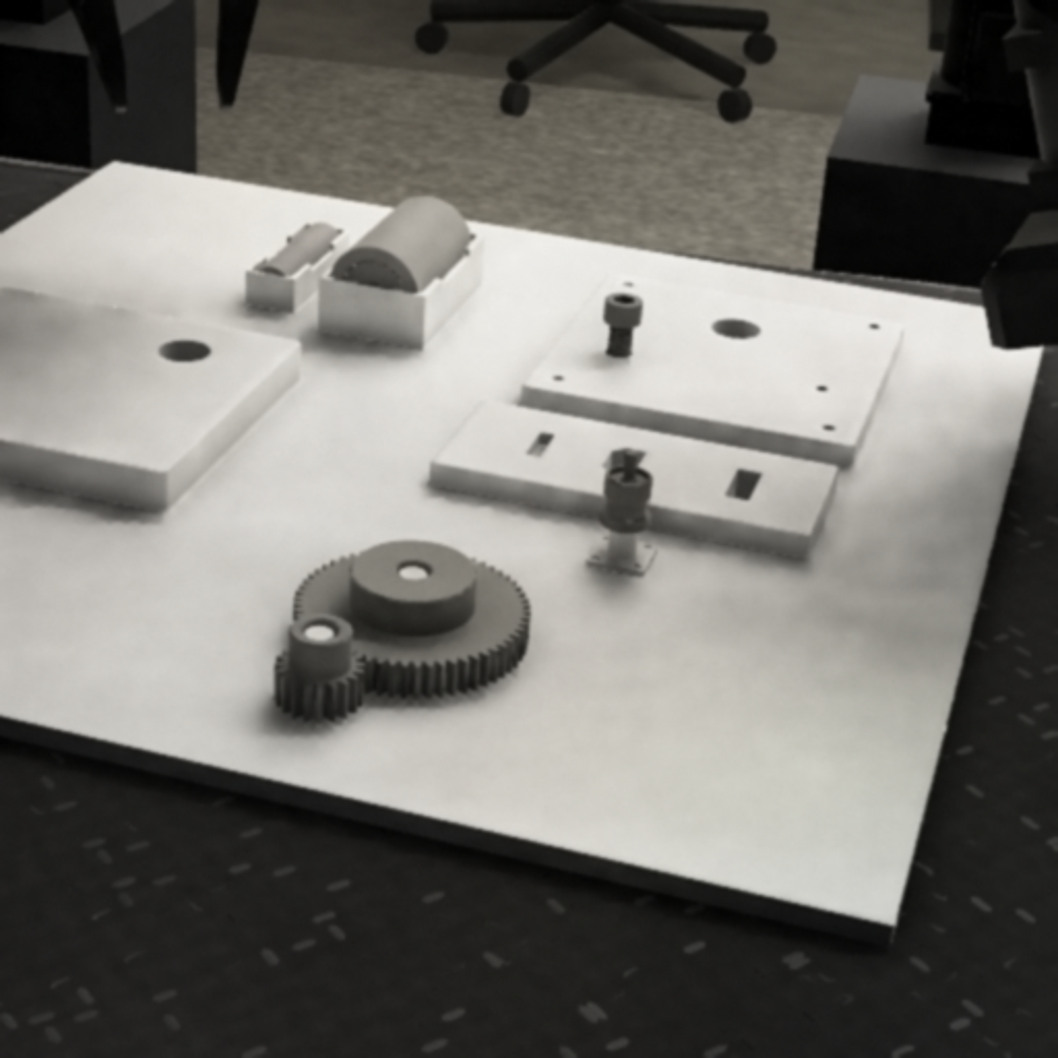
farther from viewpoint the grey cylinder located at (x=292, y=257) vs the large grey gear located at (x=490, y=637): the grey cylinder
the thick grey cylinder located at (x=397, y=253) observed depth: 29.3 inches
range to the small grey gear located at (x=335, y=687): 21.3 inches
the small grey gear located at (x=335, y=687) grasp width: 0.9 inches
